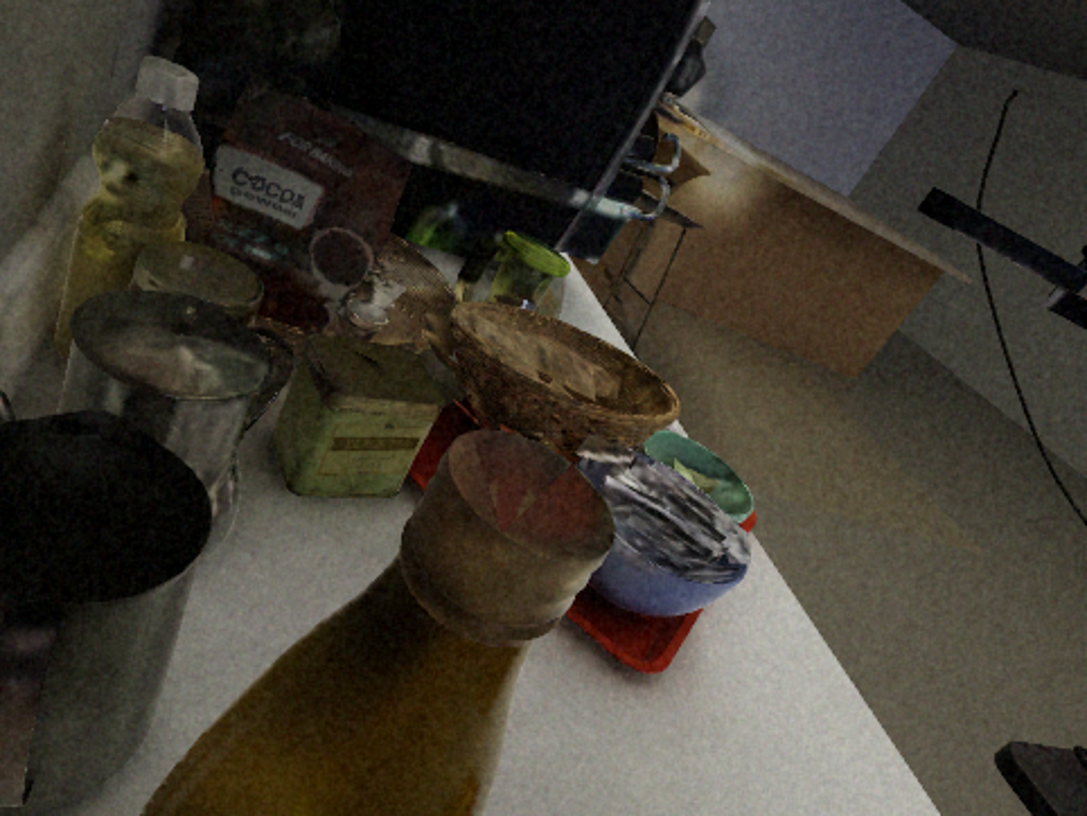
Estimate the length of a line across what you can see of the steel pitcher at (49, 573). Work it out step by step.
Actual size ≈ 14.5 cm
Endpoints: (11, 815), (76, 410)
Apparent size = sqrt((76 - 11)^2 + (815 - 410)^2) = 410 px
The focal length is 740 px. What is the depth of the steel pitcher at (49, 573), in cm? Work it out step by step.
Distance from the camera = focal length * actual size / apparent size = 740 * 14.5 / 410 = 26.2 cm
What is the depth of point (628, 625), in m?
0.544
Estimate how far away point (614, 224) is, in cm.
108.4
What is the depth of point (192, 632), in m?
0.380
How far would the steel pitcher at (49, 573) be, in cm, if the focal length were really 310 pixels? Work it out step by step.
Distance from the camera = focal length * actual size / apparent size = 310 * 14.5 / 410 = 11.0 cm
